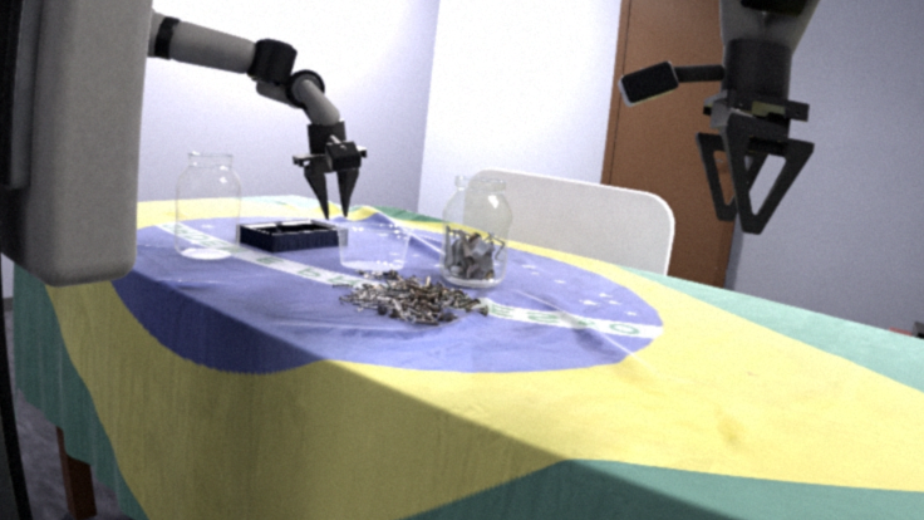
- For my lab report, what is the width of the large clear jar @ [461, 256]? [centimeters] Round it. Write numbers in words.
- ten centimetres
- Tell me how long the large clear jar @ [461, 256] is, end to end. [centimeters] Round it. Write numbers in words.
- sixteen centimetres
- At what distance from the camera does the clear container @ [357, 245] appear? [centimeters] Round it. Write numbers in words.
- ninety-seven centimetres
